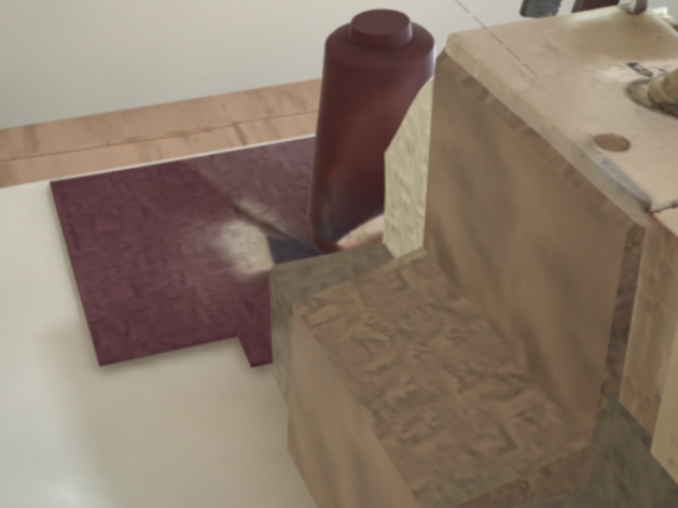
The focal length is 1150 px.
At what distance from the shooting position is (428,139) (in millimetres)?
480

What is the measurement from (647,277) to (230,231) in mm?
363

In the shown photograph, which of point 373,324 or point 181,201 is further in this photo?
point 181,201

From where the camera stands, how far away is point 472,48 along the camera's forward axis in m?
0.42

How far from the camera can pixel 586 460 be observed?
40.1cm

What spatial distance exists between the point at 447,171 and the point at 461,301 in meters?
0.05

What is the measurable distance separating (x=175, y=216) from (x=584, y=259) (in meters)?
0.36

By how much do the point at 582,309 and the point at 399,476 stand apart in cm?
8.9

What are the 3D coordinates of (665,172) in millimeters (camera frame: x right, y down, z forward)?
(100, -25, 352)

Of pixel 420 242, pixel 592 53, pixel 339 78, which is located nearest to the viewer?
pixel 592 53

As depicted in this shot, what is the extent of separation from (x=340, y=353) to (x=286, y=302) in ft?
0.22

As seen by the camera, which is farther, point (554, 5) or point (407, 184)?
point (554, 5)

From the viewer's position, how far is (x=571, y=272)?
383mm

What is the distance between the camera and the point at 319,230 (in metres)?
0.65

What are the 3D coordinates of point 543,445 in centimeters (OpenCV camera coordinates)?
(7.1, 6.6, 40.1)

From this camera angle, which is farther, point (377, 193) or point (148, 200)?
point (148, 200)

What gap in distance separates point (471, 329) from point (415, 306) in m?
0.03

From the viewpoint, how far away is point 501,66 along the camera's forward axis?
1.345 ft

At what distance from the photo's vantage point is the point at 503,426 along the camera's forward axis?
1.350 feet

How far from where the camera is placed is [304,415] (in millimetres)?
500

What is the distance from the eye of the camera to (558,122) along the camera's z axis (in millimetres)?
377

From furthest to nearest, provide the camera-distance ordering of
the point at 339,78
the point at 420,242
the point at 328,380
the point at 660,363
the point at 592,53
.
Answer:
the point at 339,78 > the point at 420,242 > the point at 328,380 > the point at 592,53 > the point at 660,363

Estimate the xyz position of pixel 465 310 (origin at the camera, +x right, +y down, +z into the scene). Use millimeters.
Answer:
(50, 23, 459)
